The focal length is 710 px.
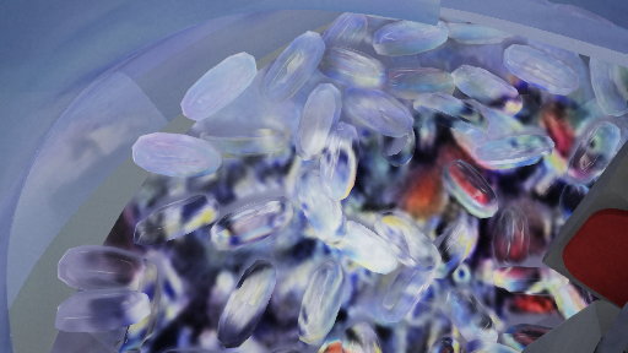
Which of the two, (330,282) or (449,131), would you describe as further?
(449,131)

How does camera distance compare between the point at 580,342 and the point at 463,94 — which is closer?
the point at 580,342

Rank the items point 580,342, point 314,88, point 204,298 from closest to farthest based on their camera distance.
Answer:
1. point 580,342
2. point 204,298
3. point 314,88

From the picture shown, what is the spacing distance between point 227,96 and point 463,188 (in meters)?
0.078

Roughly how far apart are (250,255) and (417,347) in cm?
5.8

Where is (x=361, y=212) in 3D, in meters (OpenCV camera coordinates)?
(0.014, 0.011, 0.217)

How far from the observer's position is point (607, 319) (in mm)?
88

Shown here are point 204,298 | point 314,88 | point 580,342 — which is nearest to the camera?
point 580,342

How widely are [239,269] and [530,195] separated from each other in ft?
0.317

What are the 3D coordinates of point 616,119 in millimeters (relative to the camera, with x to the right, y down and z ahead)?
(98, -18, 230)

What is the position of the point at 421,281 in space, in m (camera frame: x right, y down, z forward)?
(0.032, 0.031, 0.212)

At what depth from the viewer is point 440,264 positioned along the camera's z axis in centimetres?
21.5

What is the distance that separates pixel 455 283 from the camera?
0.223m

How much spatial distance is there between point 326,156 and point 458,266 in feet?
0.180

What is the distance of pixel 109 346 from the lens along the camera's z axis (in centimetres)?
18.1

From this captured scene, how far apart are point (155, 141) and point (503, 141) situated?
109 mm

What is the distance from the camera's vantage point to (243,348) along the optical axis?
0.198 metres

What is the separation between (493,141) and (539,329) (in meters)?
0.059

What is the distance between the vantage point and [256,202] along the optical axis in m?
0.197

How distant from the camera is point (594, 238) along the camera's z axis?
182 millimetres

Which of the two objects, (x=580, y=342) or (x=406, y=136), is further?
(x=406, y=136)

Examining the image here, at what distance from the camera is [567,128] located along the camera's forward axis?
22.9cm

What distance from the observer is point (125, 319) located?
0.577 feet
